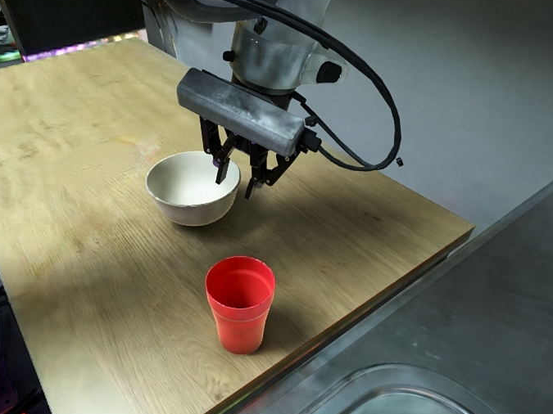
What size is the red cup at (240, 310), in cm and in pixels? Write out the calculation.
Real span ≈ 12.0 cm
Edge pixels: (240, 256), (240, 355)
Span in the image = 355 - 256 = 99 px
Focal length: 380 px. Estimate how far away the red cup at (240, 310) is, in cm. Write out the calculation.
Distance from the camera = focal length · real span / span in the image = 380 · 12.0 / 99 = 46.1 cm
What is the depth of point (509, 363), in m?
0.45
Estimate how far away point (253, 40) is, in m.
0.37
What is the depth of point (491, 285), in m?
0.53
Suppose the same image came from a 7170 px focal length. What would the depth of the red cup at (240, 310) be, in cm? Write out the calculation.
Distance from the camera = focal length · real span / span in the image = 7170 · 12.0 / 99 = 869.1 cm
